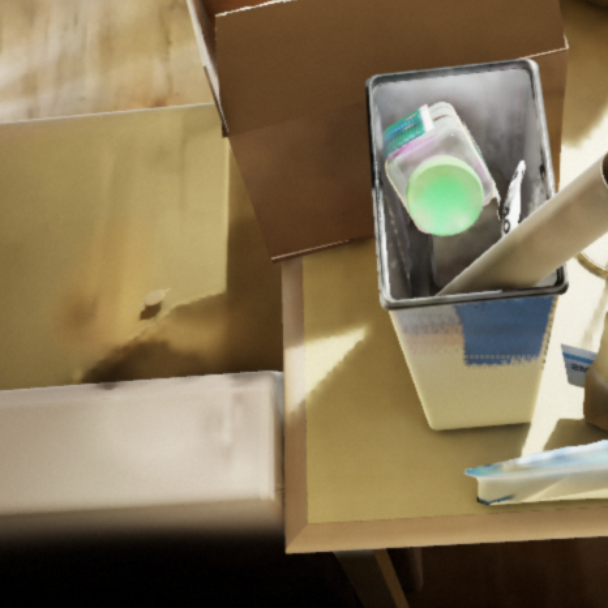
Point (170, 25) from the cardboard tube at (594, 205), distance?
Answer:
183 cm
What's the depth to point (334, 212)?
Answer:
133 cm
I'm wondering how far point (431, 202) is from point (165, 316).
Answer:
85 cm
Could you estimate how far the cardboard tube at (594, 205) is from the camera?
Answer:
86 cm
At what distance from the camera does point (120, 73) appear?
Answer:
252 cm
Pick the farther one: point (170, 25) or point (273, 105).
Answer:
point (170, 25)
